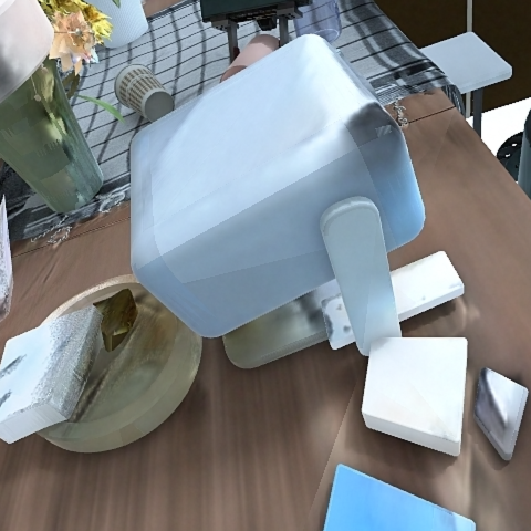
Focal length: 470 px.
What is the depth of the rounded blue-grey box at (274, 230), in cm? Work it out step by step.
Actual span ≈ 16.9 cm
Endpoints: (158, 299), (408, 152)
Apparent span = √((408 - 158)² + (299 - 152)²) = 290 px
Distance from the camera = focal length · actual span / apparent span = 470 · 16.9 / 290 = 27.4 cm
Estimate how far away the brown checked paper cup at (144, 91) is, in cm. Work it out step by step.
Actual span ≈ 7.1 cm
Endpoints: (126, 106), (159, 80)
Apparent span = √((159 - 126)² + (106 - 80)²) = 42 px
Distance from the camera = focal length · actual span / apparent span = 470 · 7.1 / 42 = 79.5 cm
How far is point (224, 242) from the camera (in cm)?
26.7
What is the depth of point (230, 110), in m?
0.327
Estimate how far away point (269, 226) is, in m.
0.265
